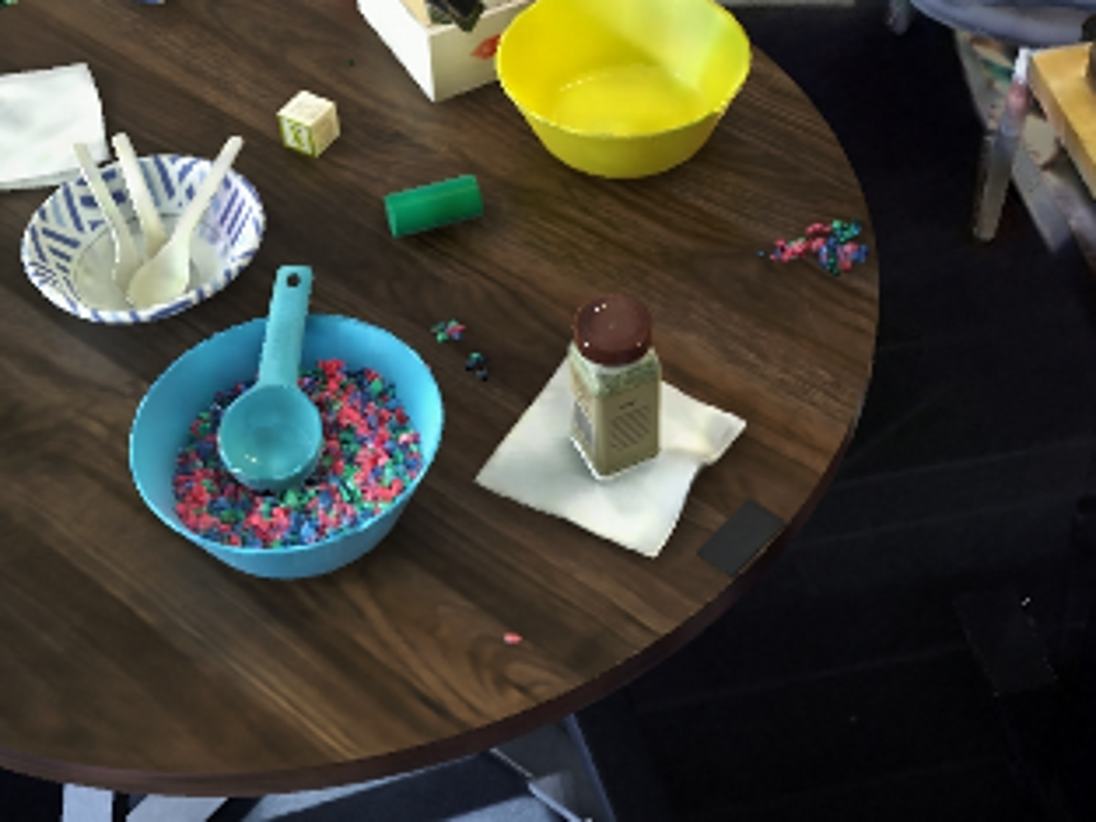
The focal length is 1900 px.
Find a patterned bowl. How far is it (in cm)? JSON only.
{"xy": [71, 274], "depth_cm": 124.8}
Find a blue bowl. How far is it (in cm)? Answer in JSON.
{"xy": [232, 365], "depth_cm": 113.2}
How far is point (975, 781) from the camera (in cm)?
212.5
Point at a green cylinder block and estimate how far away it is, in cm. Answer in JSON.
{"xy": [439, 208], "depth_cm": 126.7}
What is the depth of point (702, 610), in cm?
105.5
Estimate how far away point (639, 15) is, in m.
1.383
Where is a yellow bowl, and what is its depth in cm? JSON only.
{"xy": [597, 85], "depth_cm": 138.7}
